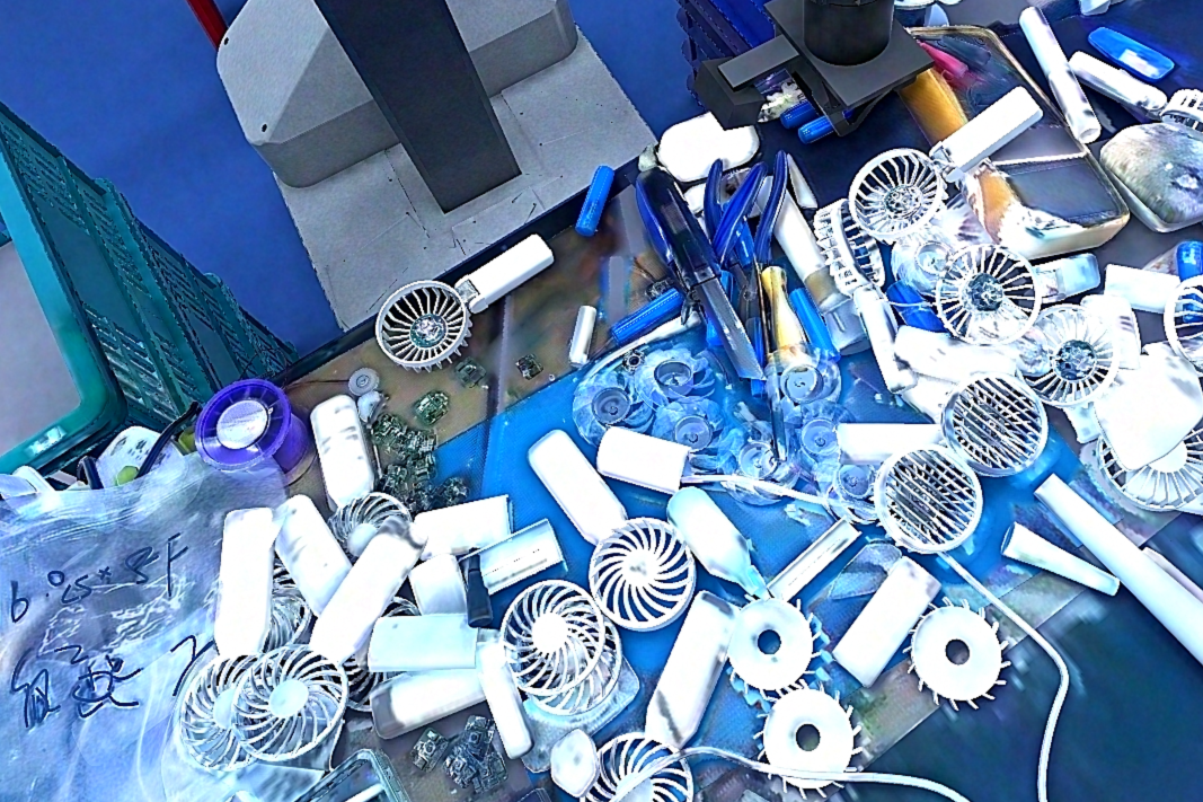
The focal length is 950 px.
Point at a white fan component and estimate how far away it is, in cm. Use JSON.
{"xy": [409, 706], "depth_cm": 53.6}
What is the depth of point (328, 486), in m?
0.612
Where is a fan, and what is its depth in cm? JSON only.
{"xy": [917, 499], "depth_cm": 56.1}
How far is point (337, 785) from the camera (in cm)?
53.6
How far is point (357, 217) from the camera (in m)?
1.336
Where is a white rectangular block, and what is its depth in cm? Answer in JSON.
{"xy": [896, 608], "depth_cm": 54.3}
